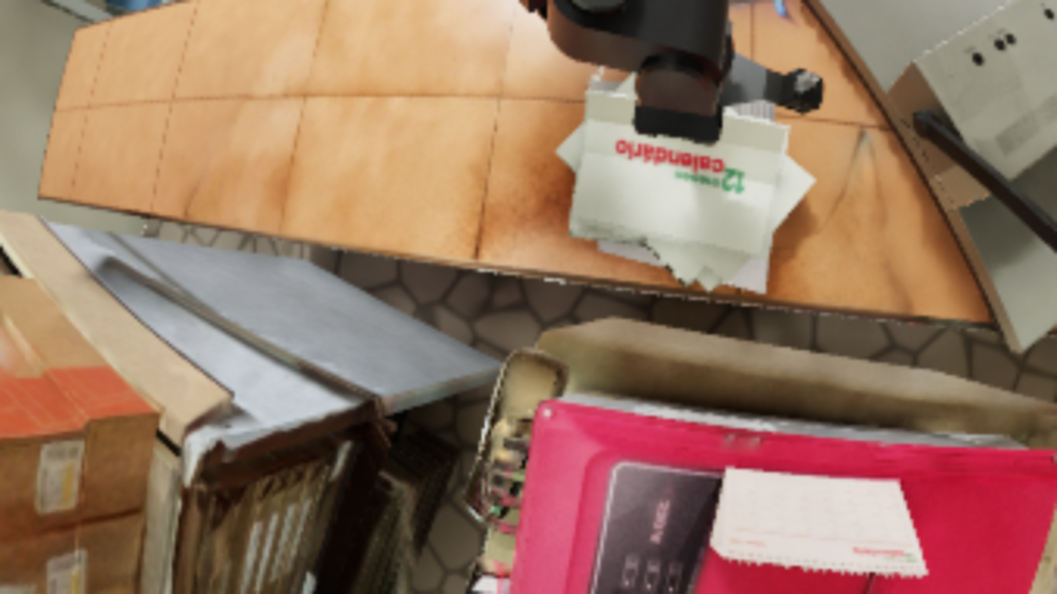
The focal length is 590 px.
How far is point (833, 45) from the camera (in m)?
0.598
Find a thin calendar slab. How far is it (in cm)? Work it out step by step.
Position in the image: (623, 182)
Endpoints: (585, 151), (771, 190)
Apparent size = √((771 − 585)² + (190 − 151)²) = 190 px
Real size ≈ 19.5 cm
Depth = focal length × real size / apparent size = 590 × 19.5 / 190 = 60.6 cm
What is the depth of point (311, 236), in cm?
75.0
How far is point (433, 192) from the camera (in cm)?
70.8
